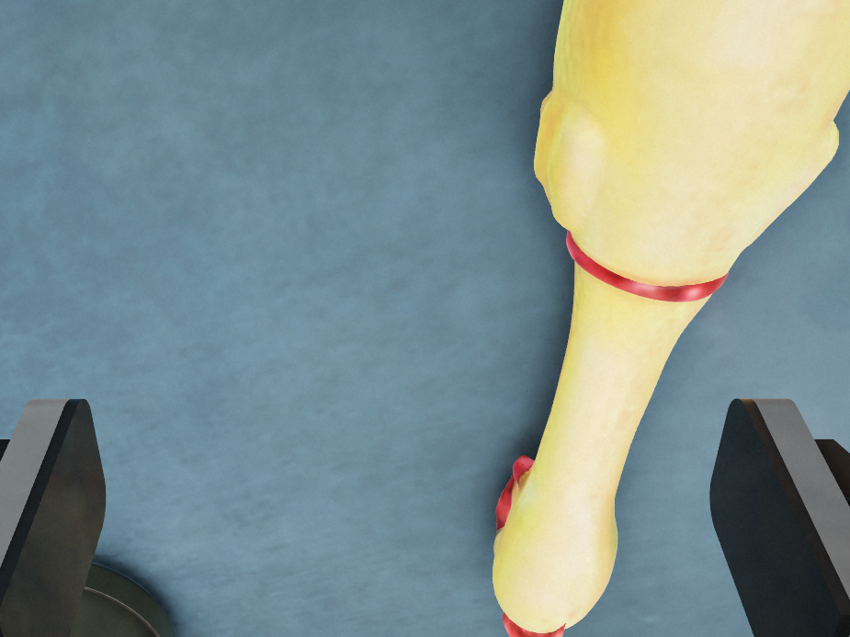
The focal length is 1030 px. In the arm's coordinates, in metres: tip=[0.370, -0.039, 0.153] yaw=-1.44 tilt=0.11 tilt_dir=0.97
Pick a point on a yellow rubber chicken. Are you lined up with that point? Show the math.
Yellow rubber chicken: pixel (651, 151)
Spot straight below the gripper: (441, 72)
Error right in the image ≈ 0.049 m
Error up in the image ≈ 0.002 m
Image right, in the arm's axes = (cos(yaw), sin(yaw)) = (cos(-1.44), sin(-1.44)) = (0.130, -0.991)
Image up, in the arm's axes = (-sin(yaw), cos(yaw)) = (0.991, 0.130)
Move = error right · image right + error up · image up = 0.049 · (0.130, -0.991) + 0.002 · (0.991, 0.130) = (0.008, -0.048) m
New position = tip + move = (0.370, -0.039) + (0.008, -0.048) = (0.378, -0.087) m
Length of the move = √(0.008² + (-0.048)²) = 0.049 m
Lined up (within 0.02 m)? 0.049 ≥ 0.02, so no
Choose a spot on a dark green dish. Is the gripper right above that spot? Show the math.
Dark green dish: pixel (111, 581)
Spot straight below the gripper: (441, 72)
Error right in the image ≈ -0.116 m
Error up in the image ≈ -0.191 m
Image right, in the arm's axes = (cos(yaw), sin(yaw)) = (cos(-1.44), sin(-1.44)) = (0.130, -0.991)
Image up, in the arm's axes = (-sin(yaw), cos(yaw)) = (0.991, 0.130)
Move = error right · image right + error up · image up = -0.116 · (0.130, -0.991) + (-0.191) · (0.991, 0.130) = (-0.204, 0.090) m
New position = tip + move = (0.370, -0.039) + (-0.204, 0.090) = (0.166, 0.051) m
Length of the move = √((-0.204)² + 0.090²) = 0.223 m
Lined up (within 0.02 m)? 0.223 ≥ 0.02, so no
